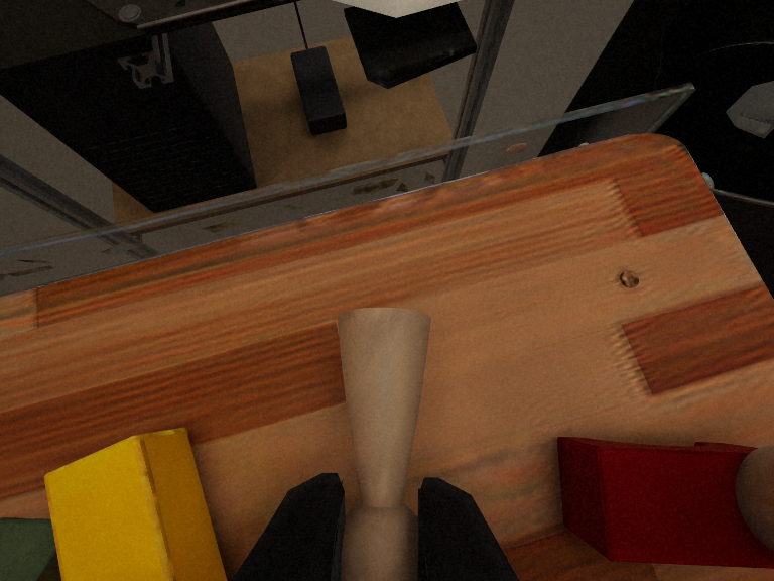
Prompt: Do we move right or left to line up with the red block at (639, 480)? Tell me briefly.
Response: Right, I think.

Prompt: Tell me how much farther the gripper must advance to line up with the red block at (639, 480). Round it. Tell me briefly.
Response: Roughly 2 cm ahead of the tips.

